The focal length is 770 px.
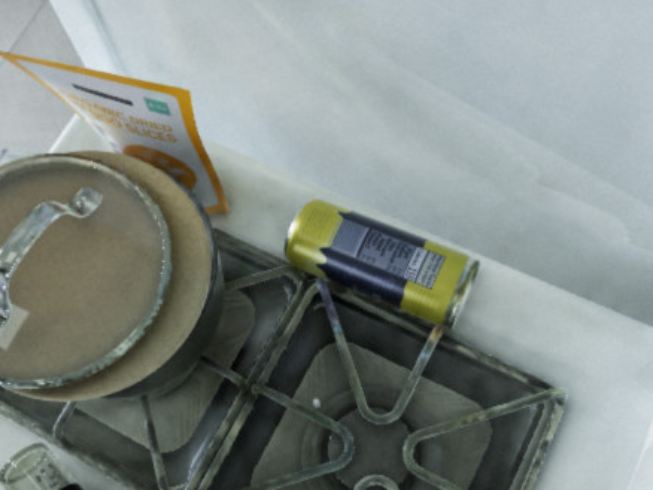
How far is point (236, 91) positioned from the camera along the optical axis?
0.722 meters

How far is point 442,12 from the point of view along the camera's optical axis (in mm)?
506

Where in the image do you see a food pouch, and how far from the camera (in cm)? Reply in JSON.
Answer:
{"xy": [170, 133], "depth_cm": 55.1}

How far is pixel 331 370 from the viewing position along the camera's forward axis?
0.627m

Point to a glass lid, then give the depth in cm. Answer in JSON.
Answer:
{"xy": [57, 237], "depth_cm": 49.8}

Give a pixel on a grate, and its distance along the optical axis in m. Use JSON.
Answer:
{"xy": [70, 447], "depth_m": 0.584}

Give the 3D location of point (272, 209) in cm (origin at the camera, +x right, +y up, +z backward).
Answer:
(-4.7, 3.1, -66.1)

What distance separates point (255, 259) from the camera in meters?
0.652

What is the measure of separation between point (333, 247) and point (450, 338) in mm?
118

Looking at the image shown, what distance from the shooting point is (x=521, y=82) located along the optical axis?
530 mm

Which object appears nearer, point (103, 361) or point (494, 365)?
point (103, 361)

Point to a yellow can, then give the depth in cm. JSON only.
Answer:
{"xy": [310, 245], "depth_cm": 59.2}

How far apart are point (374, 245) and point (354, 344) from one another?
99mm

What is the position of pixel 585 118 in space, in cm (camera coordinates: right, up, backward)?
(17.1, 8.4, -53.2)

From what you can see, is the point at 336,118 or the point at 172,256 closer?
the point at 172,256

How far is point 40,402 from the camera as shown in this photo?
62.0 centimetres

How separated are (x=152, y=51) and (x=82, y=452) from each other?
37.5 cm

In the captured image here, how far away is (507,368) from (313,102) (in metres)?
0.276

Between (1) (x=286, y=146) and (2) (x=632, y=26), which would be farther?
(1) (x=286, y=146)

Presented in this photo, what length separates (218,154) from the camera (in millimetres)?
677

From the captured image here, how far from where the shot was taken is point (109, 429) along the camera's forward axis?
0.613 meters
